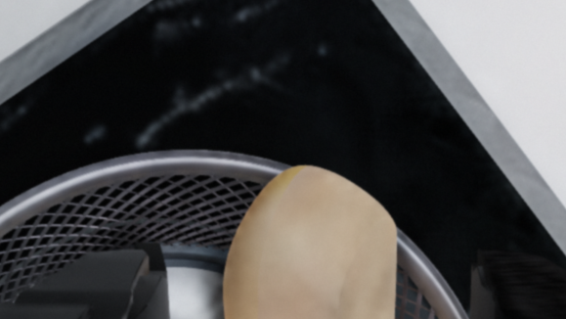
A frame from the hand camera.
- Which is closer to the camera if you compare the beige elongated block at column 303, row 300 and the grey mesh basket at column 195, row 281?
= beige elongated block
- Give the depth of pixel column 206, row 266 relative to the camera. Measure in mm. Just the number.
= 242
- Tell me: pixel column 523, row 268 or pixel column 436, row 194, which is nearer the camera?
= pixel column 523, row 268
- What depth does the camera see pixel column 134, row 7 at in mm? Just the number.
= 250
